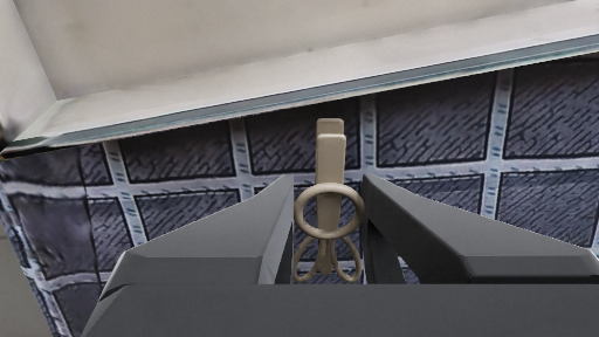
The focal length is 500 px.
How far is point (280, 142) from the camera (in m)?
0.171
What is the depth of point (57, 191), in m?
0.179
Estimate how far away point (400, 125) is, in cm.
16.8
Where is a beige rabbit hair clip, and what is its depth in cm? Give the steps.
Location: (331, 129)
Endpoints: (296, 200), (363, 201)
Size in pixels = √((363 - 296)² + (201 - 200)²) = 67 px
True size ≈ 1.8 cm
Depth = focal length · true size / size in pixels = 500 · 1.8 / 67 = 13.4 cm
